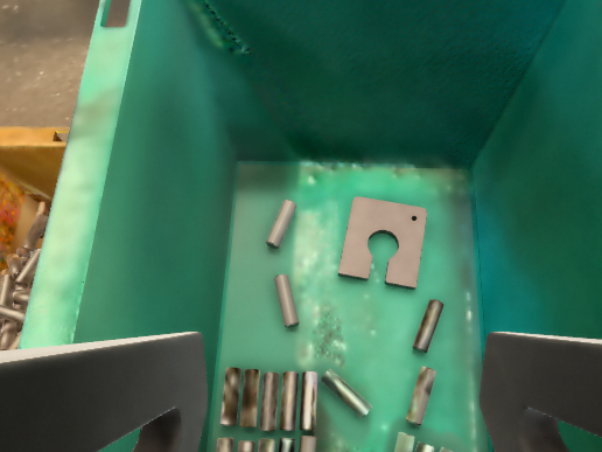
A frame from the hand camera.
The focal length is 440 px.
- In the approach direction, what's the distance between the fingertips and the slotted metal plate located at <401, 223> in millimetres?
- ~217 mm.
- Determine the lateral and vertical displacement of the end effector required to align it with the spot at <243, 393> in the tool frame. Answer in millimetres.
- Left 48 mm, then down 103 mm.
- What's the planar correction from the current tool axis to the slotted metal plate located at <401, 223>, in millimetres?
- Right 51 mm, then down 13 mm.
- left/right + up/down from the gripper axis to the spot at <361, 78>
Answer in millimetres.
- Right 19 mm, then up 71 mm.
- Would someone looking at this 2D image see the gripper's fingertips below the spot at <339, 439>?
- No.
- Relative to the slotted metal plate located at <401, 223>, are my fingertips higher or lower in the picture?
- Lower.
